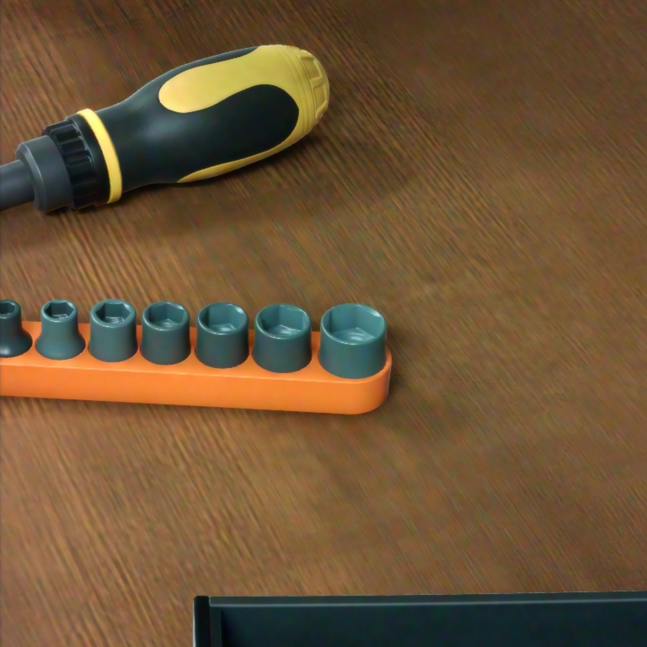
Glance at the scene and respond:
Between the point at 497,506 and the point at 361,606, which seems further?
the point at 497,506

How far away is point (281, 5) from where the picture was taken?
69.8 centimetres

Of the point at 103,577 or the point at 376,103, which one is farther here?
the point at 376,103

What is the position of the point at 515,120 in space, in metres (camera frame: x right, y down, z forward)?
(0.054, -0.057, 0.655)

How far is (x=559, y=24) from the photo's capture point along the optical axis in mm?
695

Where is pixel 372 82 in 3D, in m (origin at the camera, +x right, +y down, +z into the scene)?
(0.014, -0.069, 0.667)

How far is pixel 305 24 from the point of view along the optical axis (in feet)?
2.265

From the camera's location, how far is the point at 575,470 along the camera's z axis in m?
0.542

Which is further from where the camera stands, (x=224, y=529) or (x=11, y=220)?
(x=11, y=220)

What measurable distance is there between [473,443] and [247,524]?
6.0cm

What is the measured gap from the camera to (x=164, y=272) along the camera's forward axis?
59.5cm

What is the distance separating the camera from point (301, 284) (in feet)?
1.946

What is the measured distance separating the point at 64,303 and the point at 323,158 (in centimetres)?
11.2

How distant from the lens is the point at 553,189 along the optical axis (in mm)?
629

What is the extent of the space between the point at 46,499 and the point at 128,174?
0.363 ft

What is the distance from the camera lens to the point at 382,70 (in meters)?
0.672

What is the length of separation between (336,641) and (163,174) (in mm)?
235

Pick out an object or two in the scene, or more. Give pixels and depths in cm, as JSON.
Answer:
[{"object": "orange socket strip", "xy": [200, 384], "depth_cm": 55.0}, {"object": "largest socket", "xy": [350, 349], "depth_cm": 54.3}]
